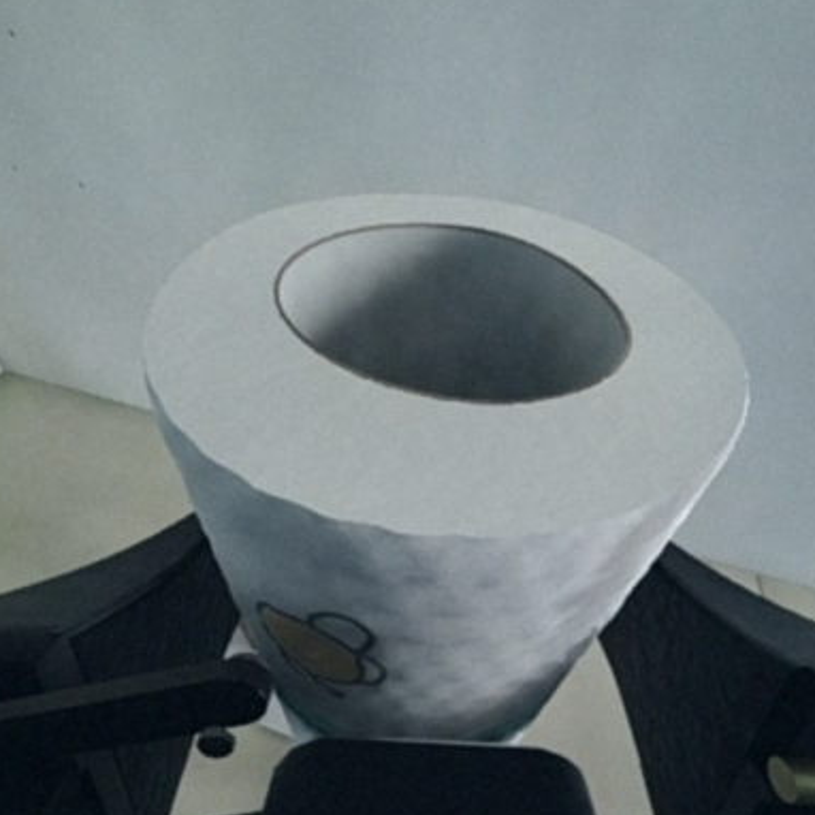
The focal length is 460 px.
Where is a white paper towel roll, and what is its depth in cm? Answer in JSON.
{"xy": [395, 442], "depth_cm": 4.3}
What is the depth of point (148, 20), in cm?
40.9
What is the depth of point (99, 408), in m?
0.853
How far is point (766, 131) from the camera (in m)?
0.346
